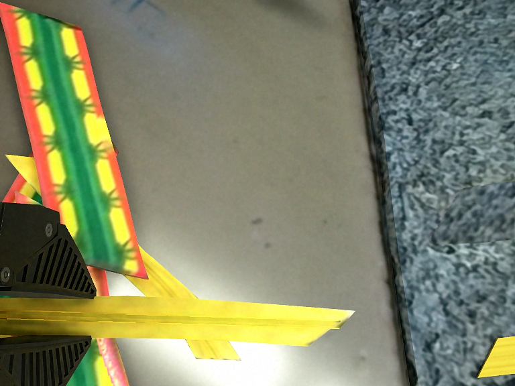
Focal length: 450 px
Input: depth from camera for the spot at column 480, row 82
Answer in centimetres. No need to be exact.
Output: 33cm
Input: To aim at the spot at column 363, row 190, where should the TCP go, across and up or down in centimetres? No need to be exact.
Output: right: 16cm, up: 9cm
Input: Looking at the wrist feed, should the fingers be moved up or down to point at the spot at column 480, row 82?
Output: up
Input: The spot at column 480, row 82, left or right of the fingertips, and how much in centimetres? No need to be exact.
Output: right: 24cm
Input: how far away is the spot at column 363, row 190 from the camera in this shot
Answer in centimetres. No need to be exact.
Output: 32cm
